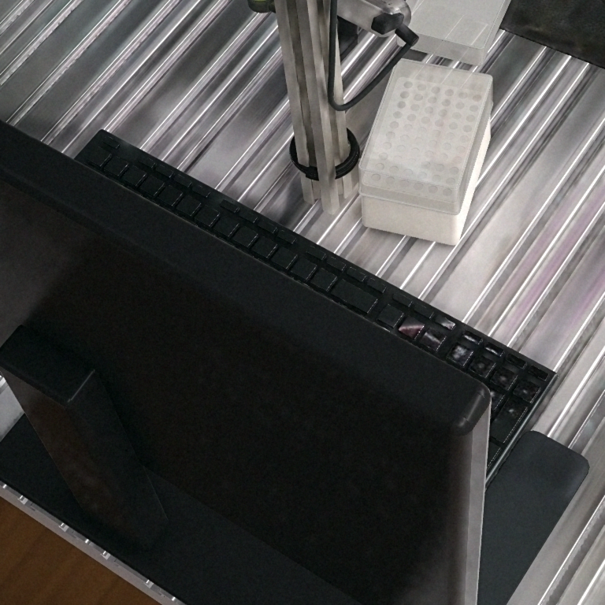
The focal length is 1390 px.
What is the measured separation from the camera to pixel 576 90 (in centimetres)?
119.2

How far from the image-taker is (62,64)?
48.92 inches

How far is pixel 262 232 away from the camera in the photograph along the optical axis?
1.11m

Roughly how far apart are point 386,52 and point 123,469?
511mm

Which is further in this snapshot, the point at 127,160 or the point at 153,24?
the point at 153,24

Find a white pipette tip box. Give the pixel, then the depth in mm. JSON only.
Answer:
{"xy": [439, 168], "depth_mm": 1049}

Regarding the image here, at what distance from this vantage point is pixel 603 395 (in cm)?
103.6

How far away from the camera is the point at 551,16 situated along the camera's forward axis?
48.01 inches

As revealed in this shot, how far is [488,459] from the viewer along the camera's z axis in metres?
0.99

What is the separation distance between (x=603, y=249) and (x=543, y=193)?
7.1cm

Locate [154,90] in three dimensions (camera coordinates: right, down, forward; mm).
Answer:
(-130, -186, 1216)

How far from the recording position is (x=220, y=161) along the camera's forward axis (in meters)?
1.17

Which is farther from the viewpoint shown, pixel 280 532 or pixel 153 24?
pixel 153 24

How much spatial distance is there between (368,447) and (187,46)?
0.71 m

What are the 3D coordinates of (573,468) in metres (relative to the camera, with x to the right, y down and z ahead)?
(0.196, 0.120, 1.002)

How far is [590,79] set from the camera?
1182 millimetres

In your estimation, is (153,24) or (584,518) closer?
(584,518)

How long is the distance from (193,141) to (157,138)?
0.04 m
